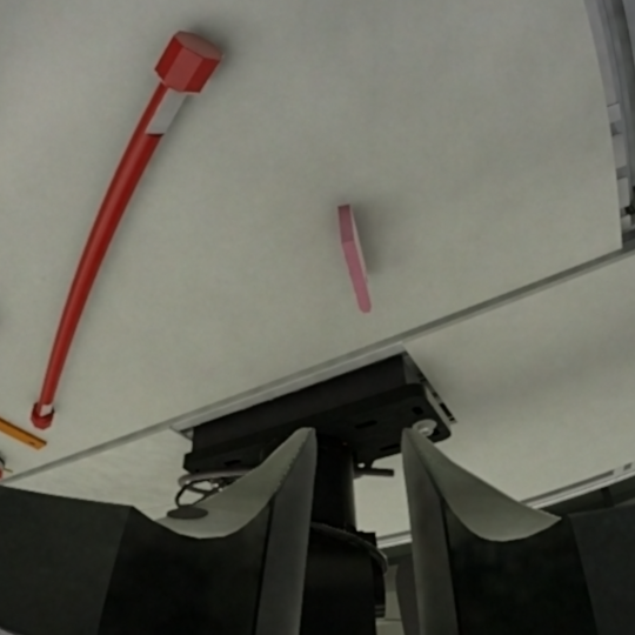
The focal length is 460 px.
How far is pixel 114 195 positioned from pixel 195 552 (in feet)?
0.57

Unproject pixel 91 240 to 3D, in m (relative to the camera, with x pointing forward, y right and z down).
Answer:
(0.200, -0.108, -0.037)

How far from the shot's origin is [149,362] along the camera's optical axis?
0.30 meters

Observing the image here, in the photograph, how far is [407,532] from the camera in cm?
65.3

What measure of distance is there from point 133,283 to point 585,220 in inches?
9.84

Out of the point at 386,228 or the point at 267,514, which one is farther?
the point at 386,228

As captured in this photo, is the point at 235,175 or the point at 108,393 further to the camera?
the point at 108,393

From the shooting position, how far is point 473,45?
5.97 inches

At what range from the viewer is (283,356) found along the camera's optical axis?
29.8 centimetres

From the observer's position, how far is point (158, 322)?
10.58 inches

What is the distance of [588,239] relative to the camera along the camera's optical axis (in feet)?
0.74

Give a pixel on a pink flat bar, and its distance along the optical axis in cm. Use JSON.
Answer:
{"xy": [352, 254], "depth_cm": 19.7}

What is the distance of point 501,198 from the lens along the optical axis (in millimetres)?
207

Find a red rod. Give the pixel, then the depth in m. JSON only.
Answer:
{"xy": [199, 55], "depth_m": 0.137}

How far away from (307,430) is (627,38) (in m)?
0.25

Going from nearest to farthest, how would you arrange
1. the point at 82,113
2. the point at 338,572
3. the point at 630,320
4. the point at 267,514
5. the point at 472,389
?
1. the point at 267,514
2. the point at 82,113
3. the point at 338,572
4. the point at 630,320
5. the point at 472,389

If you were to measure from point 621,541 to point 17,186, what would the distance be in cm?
25.1

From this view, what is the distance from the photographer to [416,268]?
0.24 metres

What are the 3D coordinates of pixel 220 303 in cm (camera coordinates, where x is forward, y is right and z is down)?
(25.9, -5.5, -0.8)
